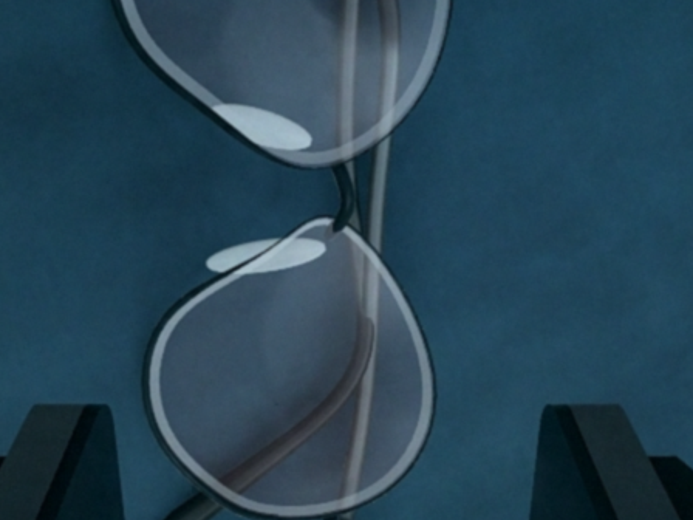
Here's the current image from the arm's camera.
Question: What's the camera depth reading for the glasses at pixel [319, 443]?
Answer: Its depth is about 159 millimeters.

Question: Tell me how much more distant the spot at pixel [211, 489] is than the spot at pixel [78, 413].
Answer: 75 millimeters behind.

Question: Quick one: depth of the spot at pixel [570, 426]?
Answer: It's roughly 91 millimeters from the lens.

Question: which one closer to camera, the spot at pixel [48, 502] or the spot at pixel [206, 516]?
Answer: The spot at pixel [48, 502] is in front.

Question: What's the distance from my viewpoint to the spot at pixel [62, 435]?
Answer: 89 millimeters from the camera.

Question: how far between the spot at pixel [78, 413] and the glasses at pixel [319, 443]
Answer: About 72 millimeters apart.

